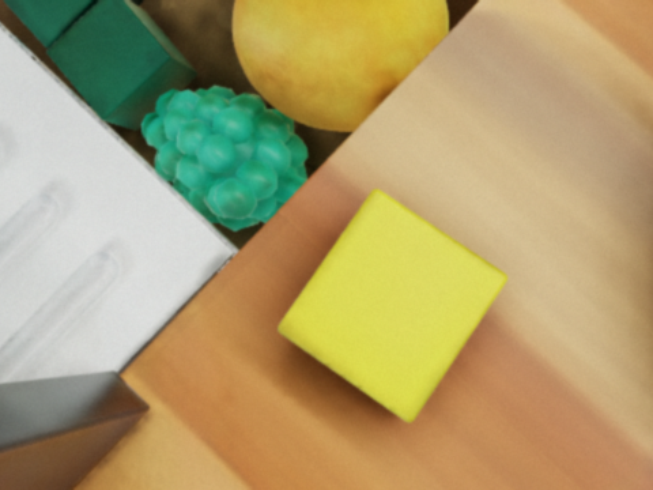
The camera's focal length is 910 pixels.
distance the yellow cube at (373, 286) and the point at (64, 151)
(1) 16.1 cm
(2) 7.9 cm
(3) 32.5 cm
2
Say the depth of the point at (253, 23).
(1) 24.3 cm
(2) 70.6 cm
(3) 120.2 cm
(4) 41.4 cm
1
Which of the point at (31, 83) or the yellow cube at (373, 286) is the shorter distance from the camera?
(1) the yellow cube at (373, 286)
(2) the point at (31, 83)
1
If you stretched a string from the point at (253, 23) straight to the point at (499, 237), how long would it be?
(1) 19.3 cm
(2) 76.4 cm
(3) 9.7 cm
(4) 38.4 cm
3
